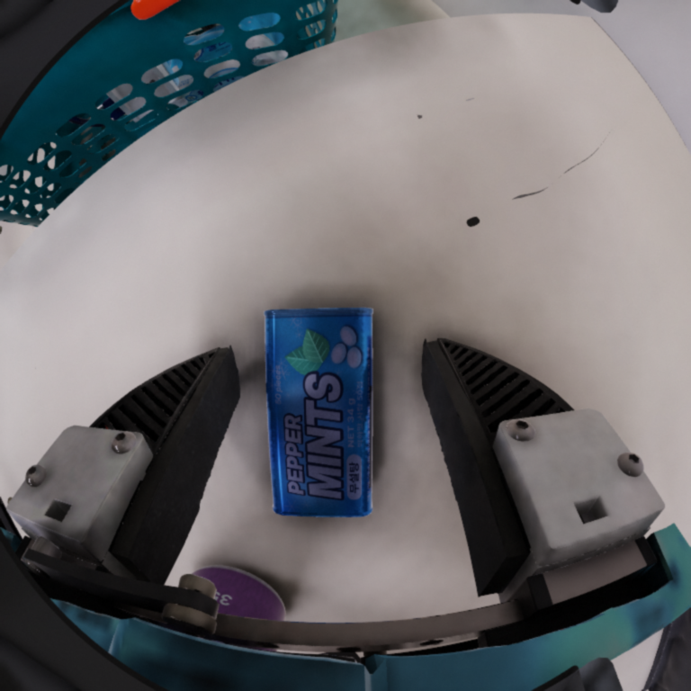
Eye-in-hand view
(1) what move, relative to the hand itself, reaches the point at [198, 1]
(A) 63 millimeters to the right, then 172 millimeters down, then 42 millimeters forward (B) 63 millimeters to the right, then 172 millimeters up, then 42 millimeters forward (C) 63 millimeters to the left, then 172 millimeters up, then 42 millimeters forward (D) 63 millimeters to the left, then 172 millimeters down, then 42 millimeters forward
Solution: (C) 63 millimeters to the left, then 172 millimeters up, then 42 millimeters forward
(2) Which of the two, the point at [150, 224] or the point at [528, 36], is closer to the fingers of the gripper?
(A) the point at [150, 224] (B) the point at [528, 36]
Solution: (A) the point at [150, 224]
